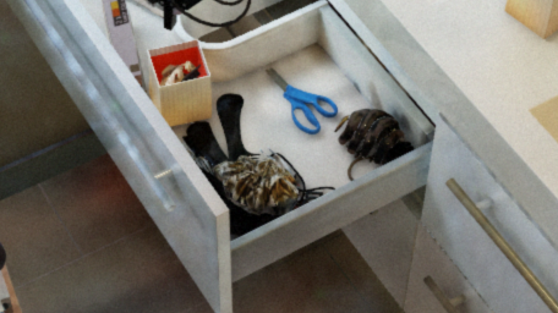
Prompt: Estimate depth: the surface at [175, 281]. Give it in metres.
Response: 2.49 m

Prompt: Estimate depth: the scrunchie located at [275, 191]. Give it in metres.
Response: 1.77 m

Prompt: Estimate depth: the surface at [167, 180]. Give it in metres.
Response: 1.72 m

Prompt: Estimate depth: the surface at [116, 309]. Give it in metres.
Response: 2.45 m

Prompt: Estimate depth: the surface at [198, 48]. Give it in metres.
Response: 1.90 m

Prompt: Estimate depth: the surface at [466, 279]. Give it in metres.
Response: 1.83 m

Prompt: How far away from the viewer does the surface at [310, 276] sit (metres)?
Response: 2.50 m

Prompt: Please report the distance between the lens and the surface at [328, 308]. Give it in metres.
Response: 2.46 m

